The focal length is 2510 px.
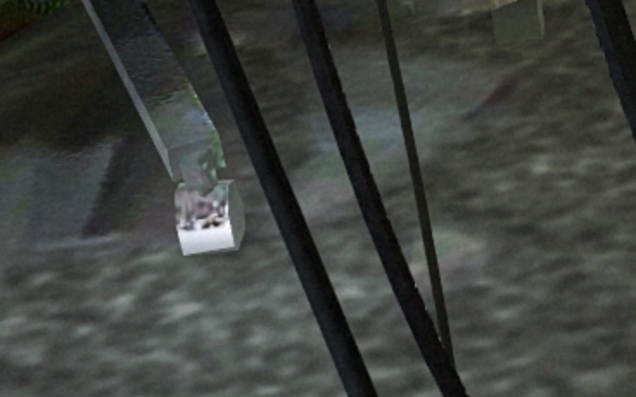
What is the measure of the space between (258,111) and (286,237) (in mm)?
36

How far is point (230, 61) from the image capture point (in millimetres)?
701

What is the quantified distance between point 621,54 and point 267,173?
0.341ft

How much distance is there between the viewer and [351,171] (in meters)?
0.709

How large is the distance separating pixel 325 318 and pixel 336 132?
54 mm

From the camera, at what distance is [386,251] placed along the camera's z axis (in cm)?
70.9

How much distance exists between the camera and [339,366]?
693 millimetres

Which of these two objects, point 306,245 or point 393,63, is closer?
point 306,245

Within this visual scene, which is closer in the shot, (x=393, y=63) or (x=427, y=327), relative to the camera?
(x=427, y=327)

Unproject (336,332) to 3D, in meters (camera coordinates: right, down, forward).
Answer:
(0.005, 0.037, 0.694)

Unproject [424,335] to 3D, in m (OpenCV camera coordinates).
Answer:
(0.030, 0.039, 0.708)

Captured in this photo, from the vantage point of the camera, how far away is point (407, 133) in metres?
1.032

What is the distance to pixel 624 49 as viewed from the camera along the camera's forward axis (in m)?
0.698

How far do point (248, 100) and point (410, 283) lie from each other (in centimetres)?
6.9

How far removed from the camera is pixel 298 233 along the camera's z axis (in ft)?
2.294

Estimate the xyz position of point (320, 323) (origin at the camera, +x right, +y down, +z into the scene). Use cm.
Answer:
(0.1, 3.5, 69.7)

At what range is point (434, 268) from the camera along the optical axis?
1.026 m

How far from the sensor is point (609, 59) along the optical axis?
70.1 centimetres
